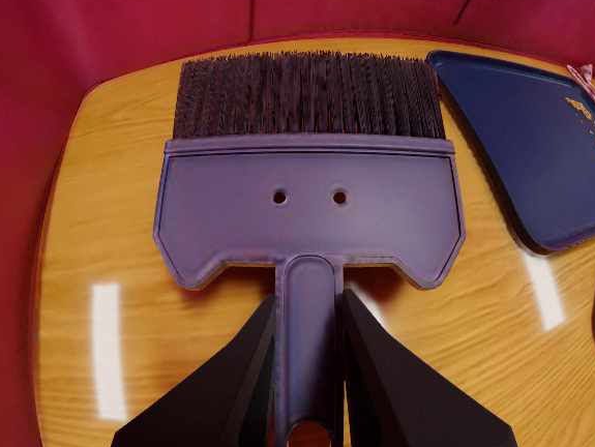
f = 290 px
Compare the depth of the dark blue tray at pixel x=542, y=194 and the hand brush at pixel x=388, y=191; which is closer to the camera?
the hand brush
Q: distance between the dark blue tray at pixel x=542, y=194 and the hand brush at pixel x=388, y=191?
around 162mm
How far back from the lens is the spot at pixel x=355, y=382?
around 83mm
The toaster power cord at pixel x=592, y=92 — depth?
around 249mm
